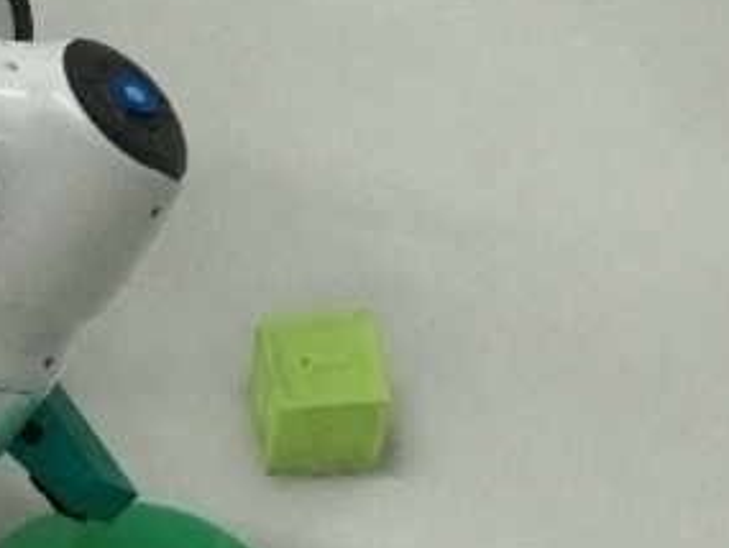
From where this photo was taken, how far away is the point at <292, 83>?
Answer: 250 centimeters
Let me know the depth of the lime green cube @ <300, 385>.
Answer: 232 centimeters
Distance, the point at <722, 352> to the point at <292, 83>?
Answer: 26 centimeters
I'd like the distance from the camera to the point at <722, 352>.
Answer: 243 centimeters
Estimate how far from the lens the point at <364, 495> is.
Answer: 235 centimeters
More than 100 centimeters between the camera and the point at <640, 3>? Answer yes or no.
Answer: yes
